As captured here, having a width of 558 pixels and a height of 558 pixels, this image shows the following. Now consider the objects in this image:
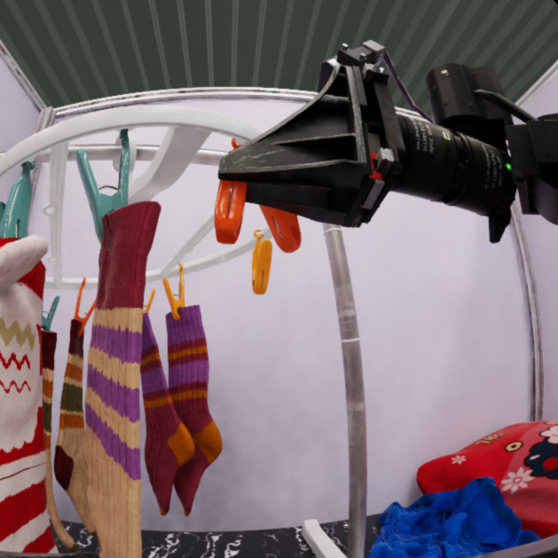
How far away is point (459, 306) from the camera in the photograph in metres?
0.66

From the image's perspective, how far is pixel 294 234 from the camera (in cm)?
24.1

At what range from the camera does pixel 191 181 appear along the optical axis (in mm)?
622

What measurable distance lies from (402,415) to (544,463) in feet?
0.99

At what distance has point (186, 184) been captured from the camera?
2.029ft

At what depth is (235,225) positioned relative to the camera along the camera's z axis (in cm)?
17.7

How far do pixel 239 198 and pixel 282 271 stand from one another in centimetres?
42.1

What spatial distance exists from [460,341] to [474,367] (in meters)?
0.07

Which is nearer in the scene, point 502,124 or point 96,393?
point 96,393

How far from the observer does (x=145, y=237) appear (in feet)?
0.36

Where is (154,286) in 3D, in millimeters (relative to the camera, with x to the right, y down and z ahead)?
(-221, 10, 554)

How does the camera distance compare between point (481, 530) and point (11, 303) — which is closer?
point (11, 303)

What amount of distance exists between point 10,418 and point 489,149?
1.087 feet

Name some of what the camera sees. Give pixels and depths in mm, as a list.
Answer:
- purple striped sock [161,442]: 369 mm
- white oval hanger [191,137]: 184 mm

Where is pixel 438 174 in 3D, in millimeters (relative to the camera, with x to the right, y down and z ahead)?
(108, -73, 196)

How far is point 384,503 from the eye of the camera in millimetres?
524

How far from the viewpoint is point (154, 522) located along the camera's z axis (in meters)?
0.44

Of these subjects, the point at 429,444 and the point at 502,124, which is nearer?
the point at 502,124
